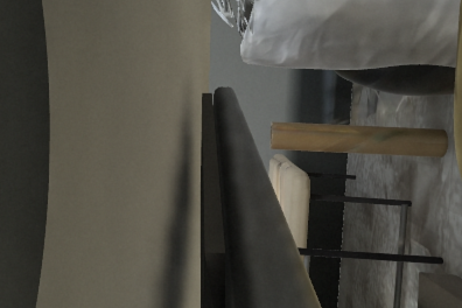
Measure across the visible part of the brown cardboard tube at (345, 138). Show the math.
True span ≈ 54.0 cm
Endpoints: (270, 135), (447, 143)
Apparent span = √((447 - 270)² + (143 - 135)²) = 177 px
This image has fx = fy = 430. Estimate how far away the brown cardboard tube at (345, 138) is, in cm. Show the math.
Depth = focal length × true span / apparent span = 430 × 54.0 / 177 = 131.2 cm
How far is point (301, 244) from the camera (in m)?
1.524
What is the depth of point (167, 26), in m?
0.049
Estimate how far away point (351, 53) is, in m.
0.771
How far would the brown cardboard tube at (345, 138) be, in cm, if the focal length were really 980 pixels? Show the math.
Depth = focal length × true span / apparent span = 980 × 54.0 / 177 = 299.0 cm
